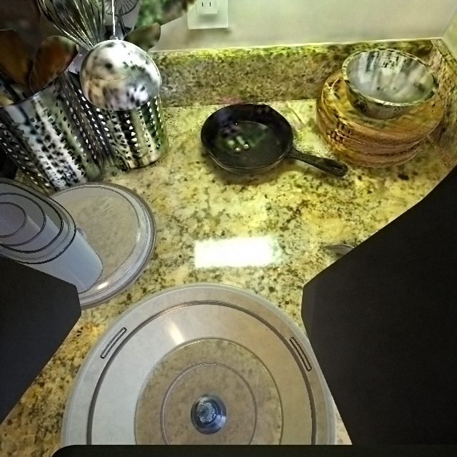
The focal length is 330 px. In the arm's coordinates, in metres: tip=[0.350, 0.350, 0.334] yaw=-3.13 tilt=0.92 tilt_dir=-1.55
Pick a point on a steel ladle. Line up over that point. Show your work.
Steel ladle: pixel (126, 67)
Where the gripper would land: (219, 388)
Gap right in the image ≈ -0.091 m
Gap up in the image ≈ 0.273 m
Image right, in the arm's axes = (cos(yaw), sin(yaw)) = (cos(-3.13), sin(-3.13)) = (-1.000, -0.012)
Image up, in the arm's axes = (-sin(yaw), cos(yaw)) = (0.012, -1.000)
Move = gap right × image right + gap up × image up = -0.091 × (-1.000, -0.012) + 0.273 × (0.012, -1.000) = (0.094, -0.272) m
Target = tip + move = (0.350, 0.350) + (0.094, -0.272) = (0.444, 0.078) m
Distance to move = √(0.094² + (-0.272)²) = 0.288 m
Already lined up (within 0.02 m)? 0.288 ≥ 0.02, so no
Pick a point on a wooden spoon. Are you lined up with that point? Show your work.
Wooden spoon: pixel (50, 64)
Where the gripper would land: (219, 388)
Gap right in the image ≈ -0.194 m
Gap up in the image ≈ 0.321 m
Image right, in the arm's axes = (cos(yaw), sin(yaw)) = (cos(-3.13), sin(-3.13)) = (-1.000, -0.012)
Image up, in the arm's axes = (-sin(yaw), cos(yaw)) = (0.012, -1.000)
Move = gap right × image right + gap up × image up = -0.194 × (-1.000, -0.012) + 0.321 × (0.012, -1.000) = (0.198, -0.319) m
Target = tip + move = (0.350, 0.350) + (0.198, -0.319) = (0.548, 0.031) m
Distance to move = √(0.198² + (-0.319)²) = 0.375 m
Lined up (within 0.02 m)? 0.375 ≥ 0.02, so no
